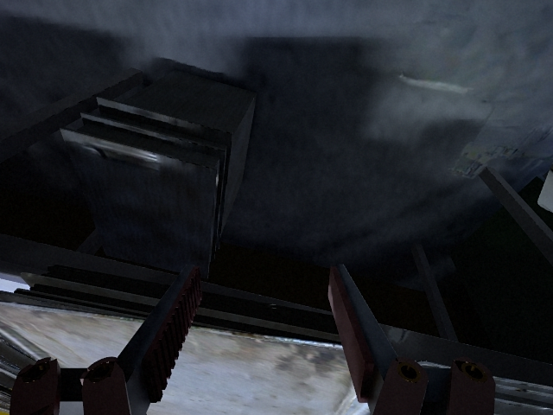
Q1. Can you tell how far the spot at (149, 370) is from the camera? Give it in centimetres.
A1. 8 cm

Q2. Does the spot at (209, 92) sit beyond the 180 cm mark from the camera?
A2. Nope

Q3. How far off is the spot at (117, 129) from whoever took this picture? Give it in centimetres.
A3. 57 cm

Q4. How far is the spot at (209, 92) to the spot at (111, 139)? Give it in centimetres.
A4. 40 cm

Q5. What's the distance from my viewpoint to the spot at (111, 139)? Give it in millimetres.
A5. 526 mm

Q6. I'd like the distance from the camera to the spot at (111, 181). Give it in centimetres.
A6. 59 cm

